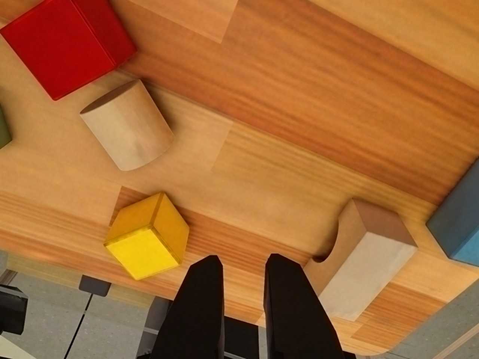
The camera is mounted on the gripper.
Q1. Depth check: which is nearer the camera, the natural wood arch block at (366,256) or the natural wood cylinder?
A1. the natural wood cylinder

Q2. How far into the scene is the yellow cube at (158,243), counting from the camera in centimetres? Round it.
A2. about 17 cm

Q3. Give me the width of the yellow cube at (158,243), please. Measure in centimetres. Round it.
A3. about 4 cm

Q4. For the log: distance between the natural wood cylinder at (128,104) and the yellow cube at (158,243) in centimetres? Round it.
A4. about 7 cm

